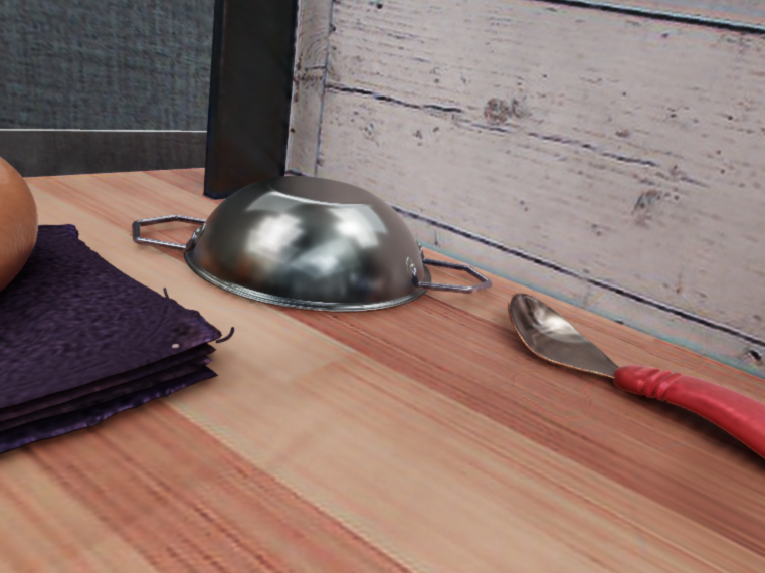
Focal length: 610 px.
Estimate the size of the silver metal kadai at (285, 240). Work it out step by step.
Physical span ~ 12.4 cm
Opposite edges: (131, 225), (424, 255)
Apparent span = sqrt((424 - 131)**2 + (255 - 225)**2) = 295 px
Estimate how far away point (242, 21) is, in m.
0.293
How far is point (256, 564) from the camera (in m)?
0.116
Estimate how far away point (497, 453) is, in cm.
16.2
